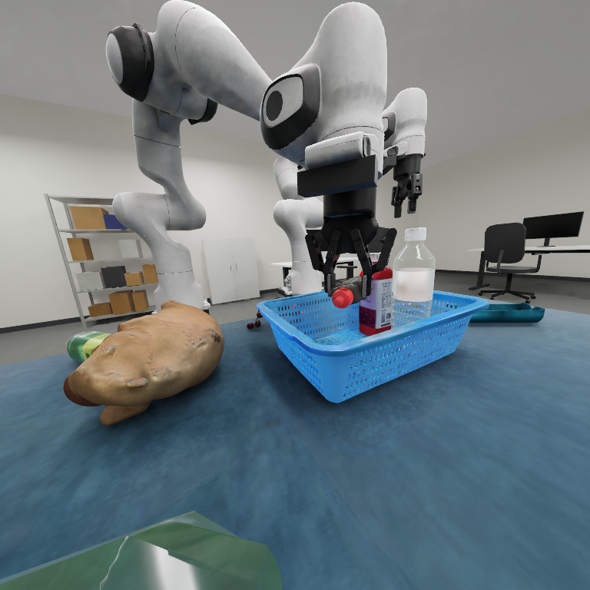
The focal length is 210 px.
<question>When you look at this photo, can you tell me which of the two, the teal trough at (505, 315) or the brown animal toy at (120, 367), is positioned farther away from the camera that took it?</question>
<answer>teal trough</answer>
<question>So how far away from us is the blue basket at (333, 365) in this picture, in cm?</question>
<answer>23.6</answer>
<question>Any idea how far the blue basket at (333, 365) is from the clear water bottle at (412, 260), in cm?</question>
<answer>22.8</answer>
<question>In this picture, how far from the camera is the clear water bottle at (412, 260), in cm?</question>
<answer>34.0</answer>
<question>Tell me the distance from the camera to the spot at pixel (1, 518). Use cm.</question>
<answer>17.5</answer>
<question>Tell me how far into the scene the spot at pixel (49, 377) sits, measured from the camera. Use cm.</question>
<answer>38.8</answer>
